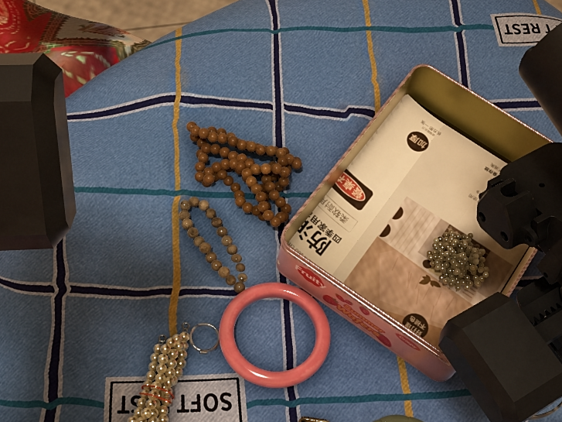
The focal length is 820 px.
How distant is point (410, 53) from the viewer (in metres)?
0.701

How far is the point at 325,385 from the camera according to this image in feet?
1.875

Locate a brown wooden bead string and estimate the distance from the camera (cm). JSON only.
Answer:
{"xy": [243, 164], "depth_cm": 61.7}

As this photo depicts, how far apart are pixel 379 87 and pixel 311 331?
0.725ft

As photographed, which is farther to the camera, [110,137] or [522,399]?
[110,137]

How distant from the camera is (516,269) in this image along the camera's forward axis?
618 mm

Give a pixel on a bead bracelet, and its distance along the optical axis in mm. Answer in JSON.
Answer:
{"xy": [215, 224], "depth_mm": 614}

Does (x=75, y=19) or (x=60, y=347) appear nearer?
(x=60, y=347)

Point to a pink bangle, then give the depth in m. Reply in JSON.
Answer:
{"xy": [230, 313], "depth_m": 0.581}

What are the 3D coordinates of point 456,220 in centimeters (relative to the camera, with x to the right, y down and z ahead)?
(13.8, 0.7, 63.8)

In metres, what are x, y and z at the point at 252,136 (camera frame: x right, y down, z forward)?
(-0.023, -0.060, 0.659)

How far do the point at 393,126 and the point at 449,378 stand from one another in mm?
208

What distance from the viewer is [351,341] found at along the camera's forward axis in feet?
1.940

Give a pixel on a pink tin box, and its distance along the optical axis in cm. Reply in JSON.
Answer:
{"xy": [433, 87], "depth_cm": 66.1}

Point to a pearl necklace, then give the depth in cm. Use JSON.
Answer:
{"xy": [165, 385], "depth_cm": 54.9}

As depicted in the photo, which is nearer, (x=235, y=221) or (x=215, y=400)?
(x=215, y=400)

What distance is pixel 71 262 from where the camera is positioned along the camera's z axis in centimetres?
58.7

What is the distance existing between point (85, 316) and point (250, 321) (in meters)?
0.116

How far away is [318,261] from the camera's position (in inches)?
24.02

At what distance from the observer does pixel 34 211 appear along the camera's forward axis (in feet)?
0.847

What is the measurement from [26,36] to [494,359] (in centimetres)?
49.7

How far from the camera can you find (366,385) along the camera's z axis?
574 mm
